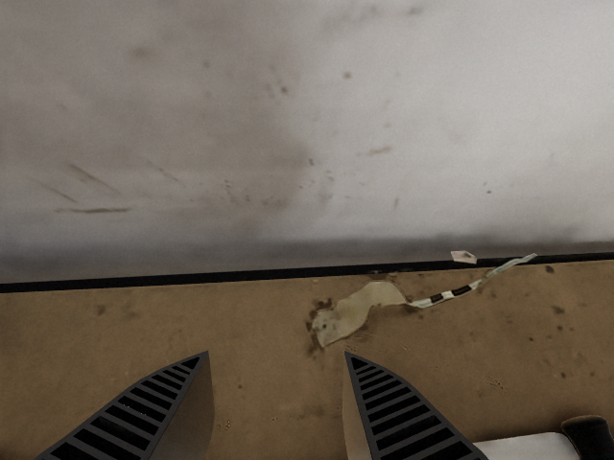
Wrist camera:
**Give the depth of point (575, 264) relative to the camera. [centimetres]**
It's 18.9 cm away.

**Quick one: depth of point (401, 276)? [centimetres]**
Approximately 18.2 cm.

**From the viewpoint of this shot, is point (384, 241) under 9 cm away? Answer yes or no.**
No

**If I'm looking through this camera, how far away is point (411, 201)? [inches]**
The depth is 6.6 in.

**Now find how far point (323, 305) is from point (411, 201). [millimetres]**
Estimated: 70 mm.

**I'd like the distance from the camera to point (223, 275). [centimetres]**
I'd say 18.0 cm.

